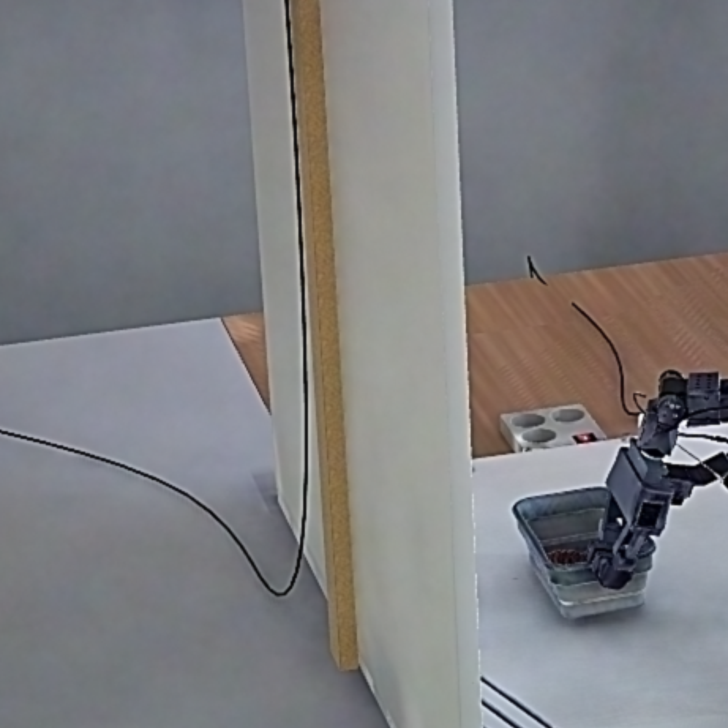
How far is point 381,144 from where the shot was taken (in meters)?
2.451

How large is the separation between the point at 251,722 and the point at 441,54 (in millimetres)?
795

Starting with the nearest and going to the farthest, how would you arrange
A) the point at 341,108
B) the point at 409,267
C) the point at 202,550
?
the point at 409,267 → the point at 341,108 → the point at 202,550

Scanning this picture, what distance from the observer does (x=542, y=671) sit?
280.7cm

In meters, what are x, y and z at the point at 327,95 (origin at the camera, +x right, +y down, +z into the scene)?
(-0.031, -0.233, 2.648)

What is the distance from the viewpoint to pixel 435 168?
89.40 inches

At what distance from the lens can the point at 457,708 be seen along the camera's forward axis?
2.451 meters

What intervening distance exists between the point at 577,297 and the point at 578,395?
0.309 m

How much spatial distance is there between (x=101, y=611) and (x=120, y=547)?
14.7 centimetres

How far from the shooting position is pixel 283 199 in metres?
2.938

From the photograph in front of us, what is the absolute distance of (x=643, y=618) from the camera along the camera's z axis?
289.6cm

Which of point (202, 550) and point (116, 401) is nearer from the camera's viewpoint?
point (202, 550)

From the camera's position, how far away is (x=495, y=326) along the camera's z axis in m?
3.666

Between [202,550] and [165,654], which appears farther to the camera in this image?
[202,550]

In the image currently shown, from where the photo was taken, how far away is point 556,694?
276.6 cm

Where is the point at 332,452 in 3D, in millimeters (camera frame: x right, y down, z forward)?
(-29, 81, 2782)

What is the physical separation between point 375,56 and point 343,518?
543mm
